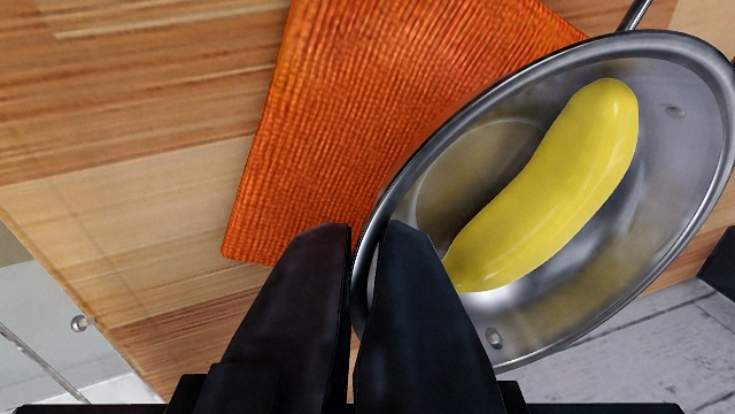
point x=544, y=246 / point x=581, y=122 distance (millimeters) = 32
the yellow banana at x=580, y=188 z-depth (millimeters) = 84
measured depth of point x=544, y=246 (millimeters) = 93
